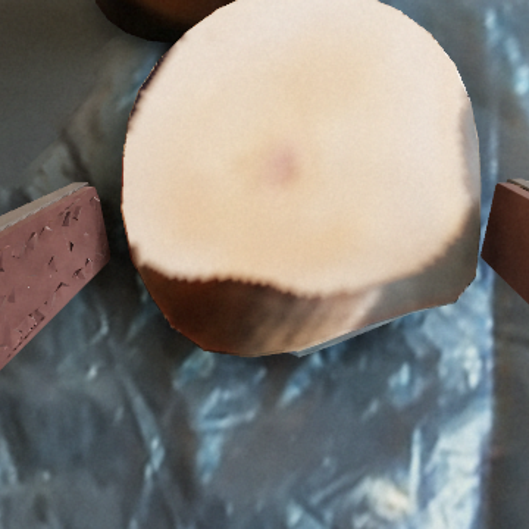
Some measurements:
To center the point at (207, 5) on the gripper's axis, what sideways and vertical motion is required? [cm] Roughly is fine.
2 cm to the left, 5 cm up.
Given the wrist camera frame, should the end effector be moved up or down to point directly at the point at (300, 68)?
Up.
From the wrist camera, does the point at (212, 44) show up left or right of the gripper?
Left.
Along the line the hand is pointing, how far ahead of the fingertips does the point at (207, 5) lie? [cm] Roughly is fine.
4 cm.
Ignoring left-right and up-down, how far ahead of the fingers along the gripper's axis is the point at (212, 44)? [cm] Roughly is fine.
2 cm.
